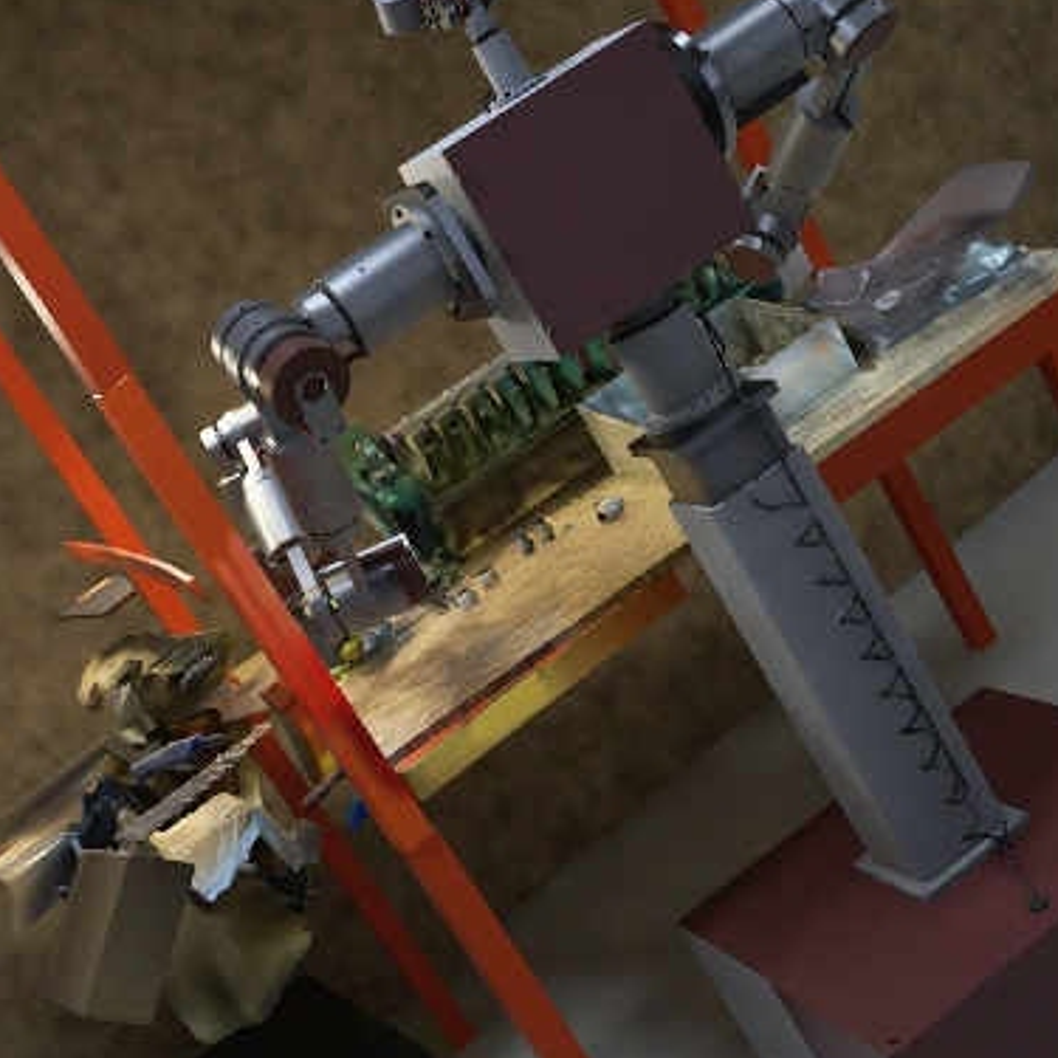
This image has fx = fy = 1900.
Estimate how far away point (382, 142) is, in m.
3.519
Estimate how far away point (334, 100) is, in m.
3.474
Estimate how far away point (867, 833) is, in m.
2.425
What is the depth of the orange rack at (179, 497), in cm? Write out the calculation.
Real size: about 65.4 cm
Edges: (112, 386), (417, 843)
Size in pixels = sqrt((417 - 112)^2 + (843 - 386)^2) = 549 px
Distance from the camera = focal length * real size / size in pixels = 1900 * 65.4 / 549 = 226.3 cm
